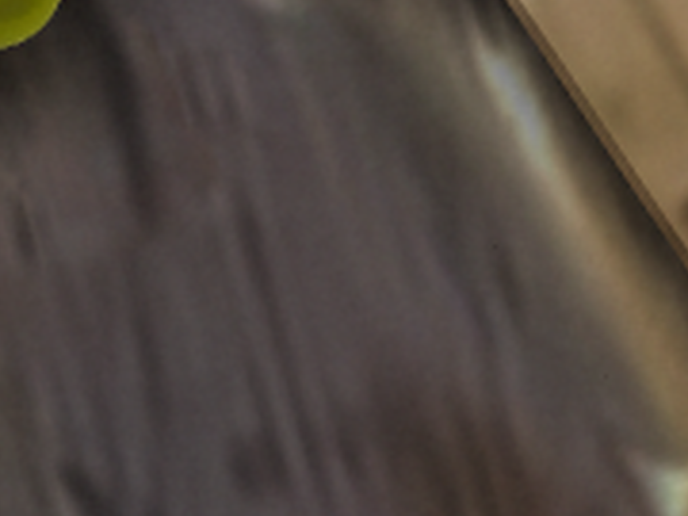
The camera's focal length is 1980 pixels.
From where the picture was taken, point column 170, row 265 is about 207 millimetres away.
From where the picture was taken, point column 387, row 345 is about 212 millimetres away.
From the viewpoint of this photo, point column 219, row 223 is 209 millimetres away.
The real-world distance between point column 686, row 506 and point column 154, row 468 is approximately 58 millimetres.
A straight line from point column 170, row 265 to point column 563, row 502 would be 49 millimetres long.
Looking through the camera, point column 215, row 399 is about 207 millimetres away.
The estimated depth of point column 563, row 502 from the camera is 216 millimetres.
